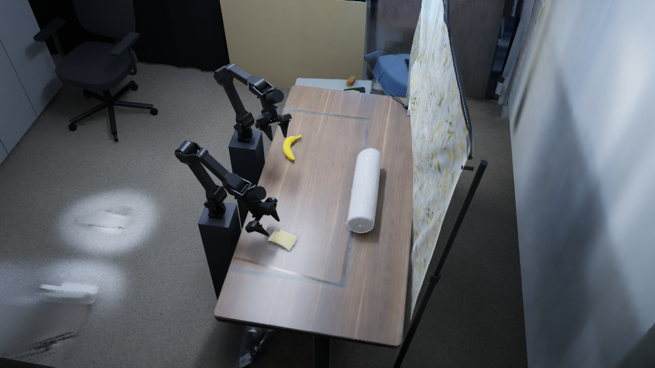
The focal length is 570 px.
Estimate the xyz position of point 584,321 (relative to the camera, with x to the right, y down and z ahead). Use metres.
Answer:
(1.042, 0.559, 2.301)

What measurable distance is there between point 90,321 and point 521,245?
2554 mm

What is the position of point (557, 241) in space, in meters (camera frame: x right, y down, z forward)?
(1.128, 0.284, 2.781)

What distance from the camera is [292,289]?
2.293 meters

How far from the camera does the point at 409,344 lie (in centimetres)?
226.1

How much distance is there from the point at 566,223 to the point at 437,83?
3.471 ft

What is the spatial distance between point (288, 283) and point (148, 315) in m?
1.257

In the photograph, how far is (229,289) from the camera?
2.290 meters

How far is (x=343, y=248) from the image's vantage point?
243.1 cm

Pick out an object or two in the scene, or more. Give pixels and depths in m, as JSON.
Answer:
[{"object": "white cylindrical roll", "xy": [369, 159], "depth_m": 2.627}]

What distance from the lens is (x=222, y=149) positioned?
407.8cm

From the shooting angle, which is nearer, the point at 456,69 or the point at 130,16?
the point at 456,69

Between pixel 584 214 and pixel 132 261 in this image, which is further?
pixel 132 261

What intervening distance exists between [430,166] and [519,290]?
155.5cm

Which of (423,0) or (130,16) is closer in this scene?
(423,0)

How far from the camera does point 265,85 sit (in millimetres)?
2514

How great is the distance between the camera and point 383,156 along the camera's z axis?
2.810 m

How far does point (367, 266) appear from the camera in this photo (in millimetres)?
2370
